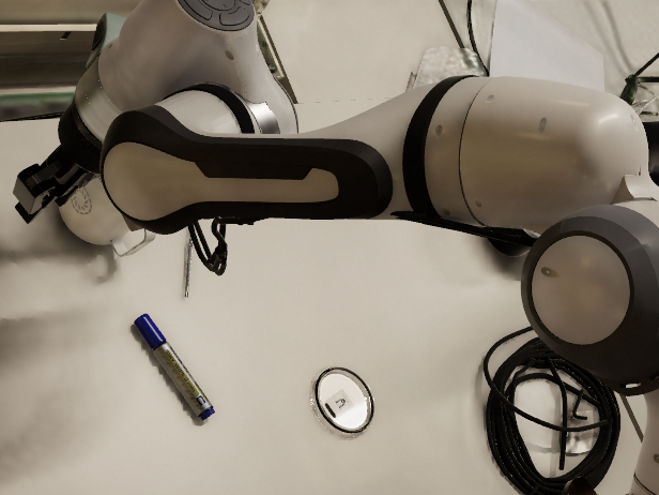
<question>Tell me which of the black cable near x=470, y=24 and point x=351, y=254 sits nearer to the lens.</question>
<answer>It's point x=351, y=254.</answer>
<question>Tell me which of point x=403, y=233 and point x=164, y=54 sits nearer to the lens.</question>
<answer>It's point x=164, y=54.</answer>
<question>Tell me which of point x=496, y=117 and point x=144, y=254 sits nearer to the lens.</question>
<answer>It's point x=496, y=117.</answer>
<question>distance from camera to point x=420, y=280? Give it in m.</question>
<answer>Close to 1.72 m.</answer>
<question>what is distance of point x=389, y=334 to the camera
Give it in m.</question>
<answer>1.65 m.</answer>
